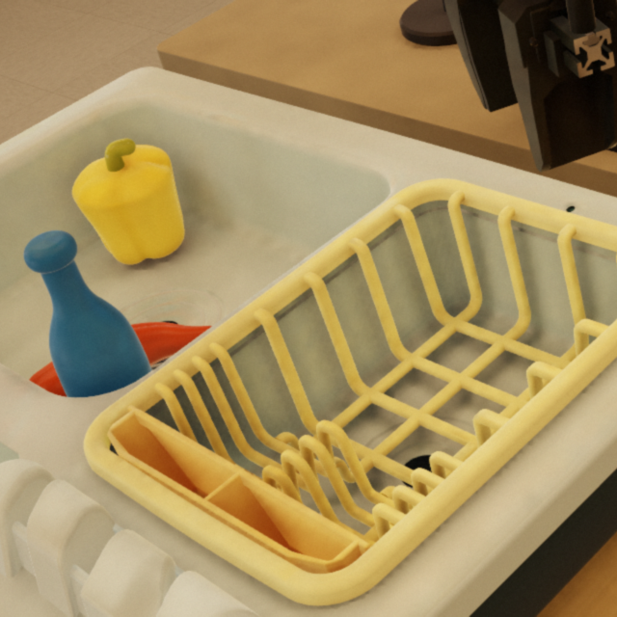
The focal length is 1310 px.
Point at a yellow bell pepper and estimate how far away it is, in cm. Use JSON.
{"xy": [138, 209], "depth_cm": 61.1}
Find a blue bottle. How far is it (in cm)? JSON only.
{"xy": [100, 350], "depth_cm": 46.1}
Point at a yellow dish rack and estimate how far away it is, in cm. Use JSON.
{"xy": [291, 563], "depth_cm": 37.0}
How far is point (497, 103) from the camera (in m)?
0.391
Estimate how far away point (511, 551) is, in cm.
36.6
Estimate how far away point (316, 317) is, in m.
0.495
